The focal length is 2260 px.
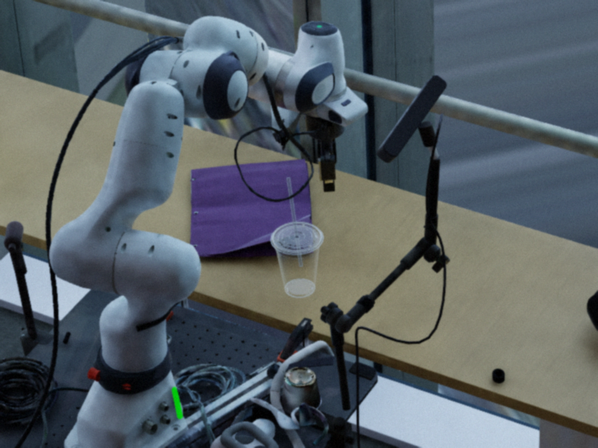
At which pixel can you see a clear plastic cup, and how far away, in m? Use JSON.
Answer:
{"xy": [295, 283], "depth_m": 4.221}

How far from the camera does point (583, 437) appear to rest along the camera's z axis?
13.000 ft

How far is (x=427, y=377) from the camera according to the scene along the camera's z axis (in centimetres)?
407.6

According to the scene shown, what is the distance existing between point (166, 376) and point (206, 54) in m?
0.552

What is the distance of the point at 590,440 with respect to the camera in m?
3.958

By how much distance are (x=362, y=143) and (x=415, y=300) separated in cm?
62.0

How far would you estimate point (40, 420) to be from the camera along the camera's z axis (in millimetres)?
4013

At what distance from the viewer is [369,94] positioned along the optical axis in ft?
14.805

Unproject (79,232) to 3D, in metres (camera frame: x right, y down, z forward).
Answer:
(-0.358, 0.015, 3.699)

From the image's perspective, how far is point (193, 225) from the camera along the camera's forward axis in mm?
4432

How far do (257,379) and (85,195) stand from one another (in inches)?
29.00

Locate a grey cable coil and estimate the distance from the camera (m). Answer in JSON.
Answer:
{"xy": [183, 388], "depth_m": 3.994}

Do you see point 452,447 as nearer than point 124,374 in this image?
No

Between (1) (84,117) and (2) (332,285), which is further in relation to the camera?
(1) (84,117)

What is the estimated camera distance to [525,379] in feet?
13.234

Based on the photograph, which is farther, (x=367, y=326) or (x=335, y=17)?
(x=335, y=17)

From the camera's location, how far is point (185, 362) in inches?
161.20

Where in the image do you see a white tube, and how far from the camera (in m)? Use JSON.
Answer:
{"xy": [275, 387], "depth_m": 3.961}

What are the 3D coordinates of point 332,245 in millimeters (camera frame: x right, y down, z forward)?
(65, 41, 4372)

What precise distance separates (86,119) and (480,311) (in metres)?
1.041
